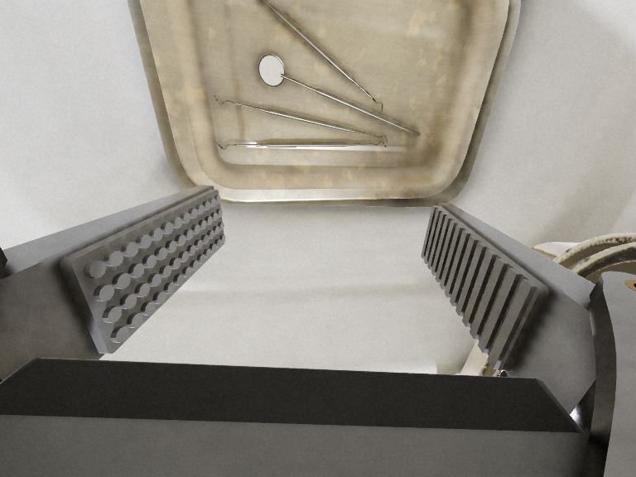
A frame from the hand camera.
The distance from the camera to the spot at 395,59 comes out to two hundred two millimetres.
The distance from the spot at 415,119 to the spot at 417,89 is twenty-five millimetres.
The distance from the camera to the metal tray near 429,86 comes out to two hundred sixteen millimetres.
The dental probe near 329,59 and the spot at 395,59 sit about fifty-nine millimetres from each other.
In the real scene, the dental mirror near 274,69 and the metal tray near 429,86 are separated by one hundred thirty-eight millimetres, point to point.
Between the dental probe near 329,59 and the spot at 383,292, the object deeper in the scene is the spot at 383,292.
